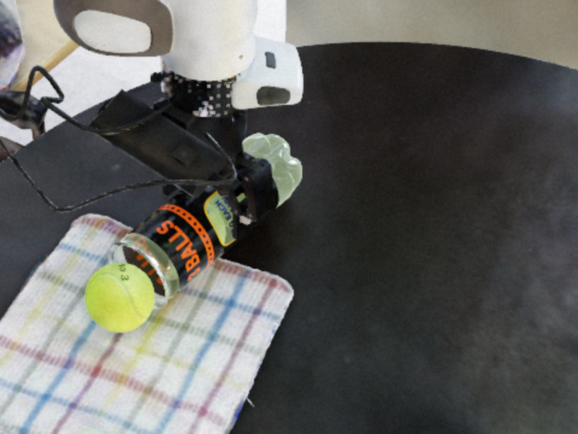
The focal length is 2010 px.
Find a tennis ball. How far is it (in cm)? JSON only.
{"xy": [117, 301], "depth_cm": 189.9}
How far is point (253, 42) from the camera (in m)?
1.838
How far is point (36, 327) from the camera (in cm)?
194.6
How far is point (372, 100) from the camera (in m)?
2.171
